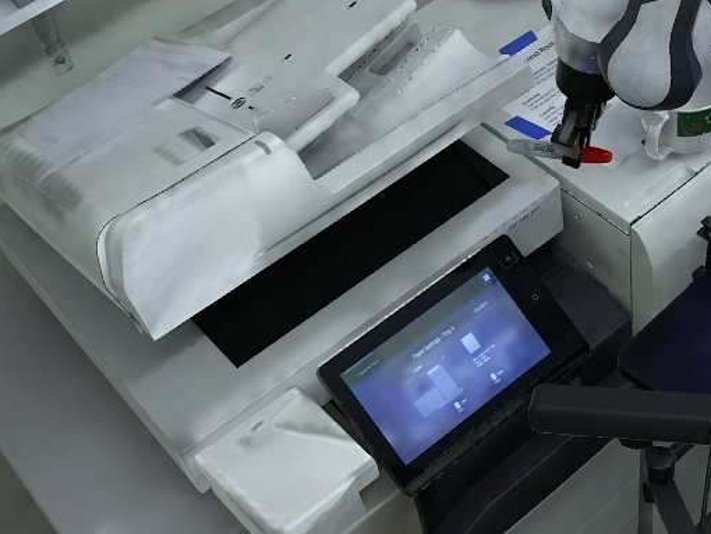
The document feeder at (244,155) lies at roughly 1.28 m from the camera.
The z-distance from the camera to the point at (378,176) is 1.37 m.
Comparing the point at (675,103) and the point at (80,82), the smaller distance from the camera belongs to the point at (675,103).
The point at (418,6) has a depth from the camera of 2.13 m.
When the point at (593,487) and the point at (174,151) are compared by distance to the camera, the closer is the point at (174,151).
